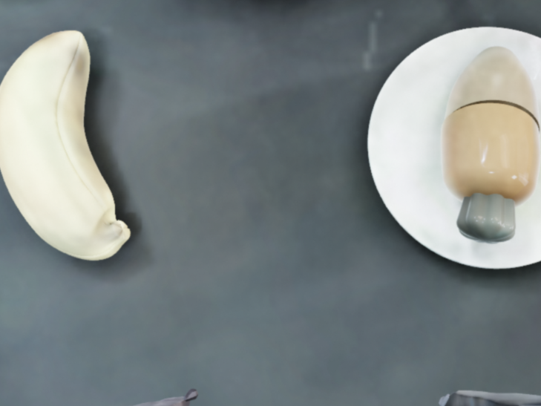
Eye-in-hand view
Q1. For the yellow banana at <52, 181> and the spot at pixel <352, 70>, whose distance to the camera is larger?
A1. the spot at pixel <352, 70>

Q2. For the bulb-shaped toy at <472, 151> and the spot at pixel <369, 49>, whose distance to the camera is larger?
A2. the spot at pixel <369, 49>

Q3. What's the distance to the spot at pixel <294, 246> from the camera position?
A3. ~283 millimetres

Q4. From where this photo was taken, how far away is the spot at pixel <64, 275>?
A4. ~282 millimetres

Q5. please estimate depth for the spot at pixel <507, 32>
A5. ~282 millimetres

